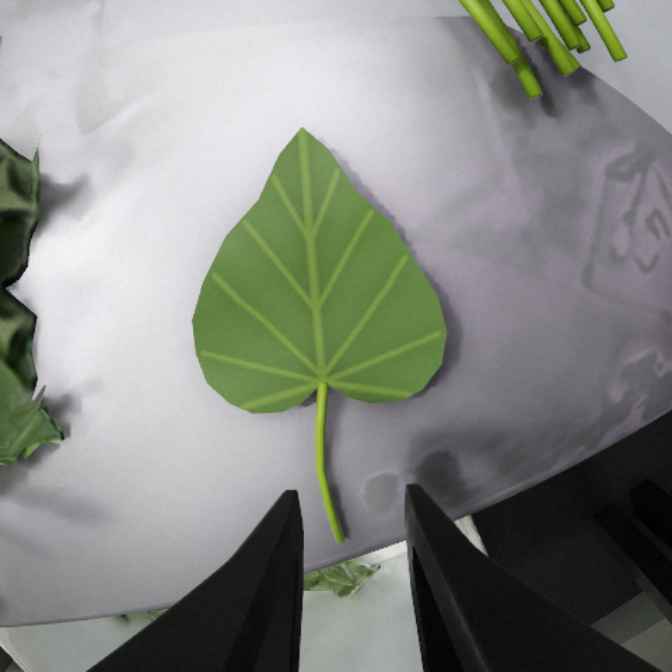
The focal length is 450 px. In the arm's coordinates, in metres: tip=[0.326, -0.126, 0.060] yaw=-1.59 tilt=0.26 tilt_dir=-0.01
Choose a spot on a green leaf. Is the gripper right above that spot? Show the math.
Green leaf: at (343, 272)
Going straight down, the gripper lands at: (351, 441)
Gap right in the image ≈ 0.001 m
Gap up in the image ≈ 0.054 m
Image right, in the arm's axes = (cos(yaw), sin(yaw)) = (cos(-1.59), sin(-1.59)) = (-0.019, -1.000)
Image up, in the arm's axes = (-sin(yaw), cos(yaw)) = (1.000, -0.019)
Move = gap right · image right + gap up · image up = 0.001 · (-0.019, -1.000) + 0.054 · (1.000, -0.019) = (0.054, -0.002) m
Target = tip + move = (0.326, -0.126) + (0.054, -0.002) = (0.380, -0.128) m
Length of the move = √(0.054² + (-0.002)²) = 0.054 m
Lined up (within 0.02 m)? 0.054 ≥ 0.02, so no
